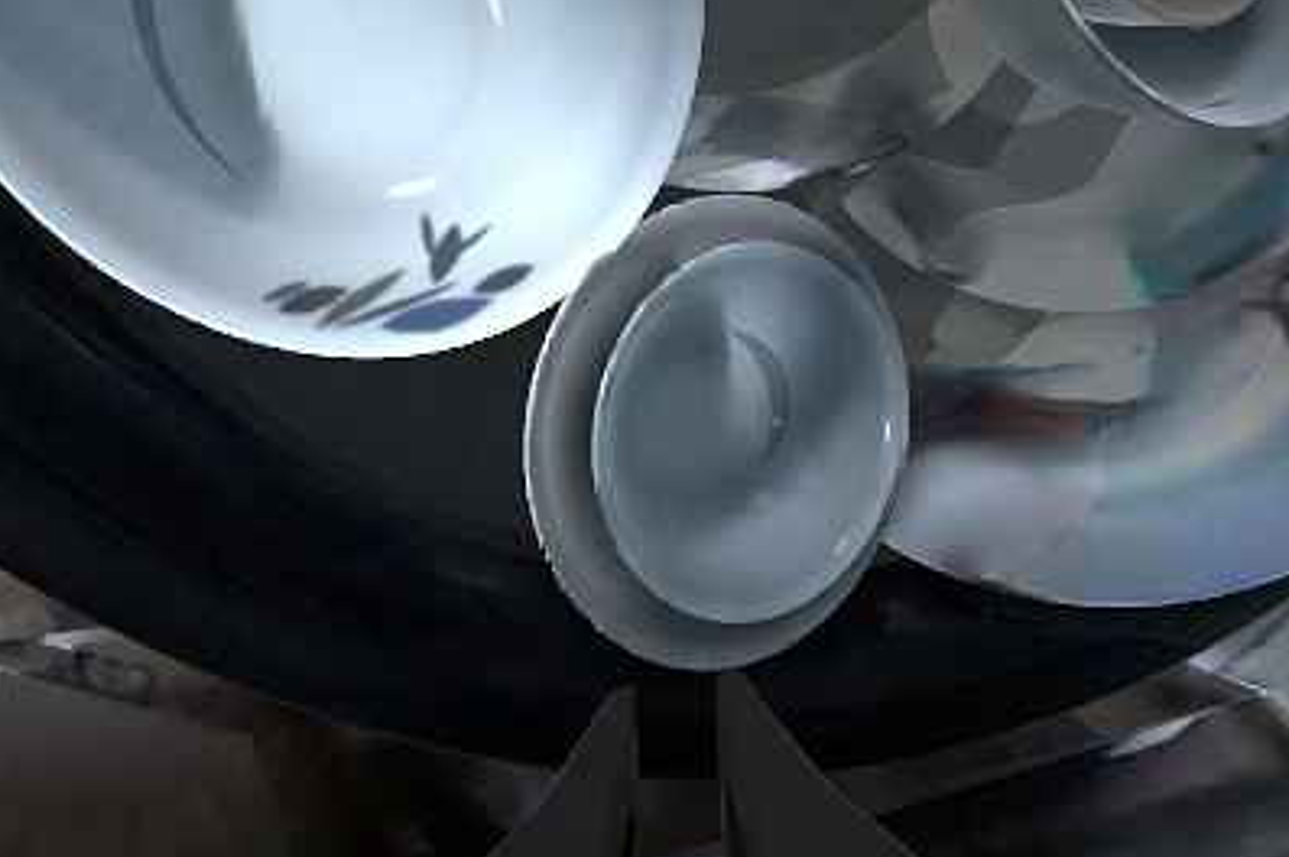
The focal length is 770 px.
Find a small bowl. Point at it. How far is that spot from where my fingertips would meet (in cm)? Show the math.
Where the fingertips would meet: at (676, 715), depth ≈ 11.2 cm
Small bowl: at (764, 524), depth ≈ 25.9 cm
Forward = object depth - fingertip depth = 25.9 - 11.2 = 14.7 cm
Right of the fingertips ≈ 3.1 cm
Down from the fingertips ≈ -1.7 cm
Total distance = sqrt(forward^2 + right^2 + down^2) = sqrt(14.7^2 + 3.1^2 + (-1.7)^2) = 15.1 cm
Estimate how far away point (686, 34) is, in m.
0.182
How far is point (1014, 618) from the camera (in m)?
0.262
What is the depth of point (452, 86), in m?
0.219
